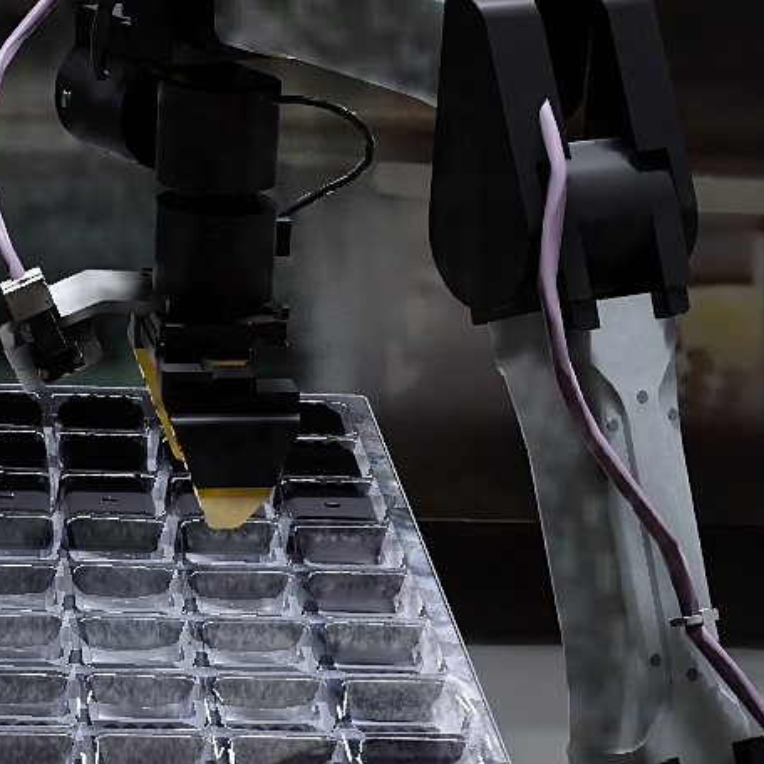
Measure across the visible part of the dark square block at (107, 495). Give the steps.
Real size ≈ 4.9 cm
Endpoints: (60, 494), (152, 496)
Size in the image = √((152 − 60)² + (496 − 494)²) = 92 px
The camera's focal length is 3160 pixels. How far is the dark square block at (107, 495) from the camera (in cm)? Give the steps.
Distance from the camera = focal length × real size ÷ size in the image = 3160 × 4.9 ÷ 92 = 168.3 cm
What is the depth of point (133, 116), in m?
1.484
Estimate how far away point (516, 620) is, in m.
1.796
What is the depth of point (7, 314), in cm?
185.6
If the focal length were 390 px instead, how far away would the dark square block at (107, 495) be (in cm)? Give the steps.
Distance from the camera = focal length × real size ÷ size in the image = 390 × 4.9 ÷ 92 = 20.8 cm
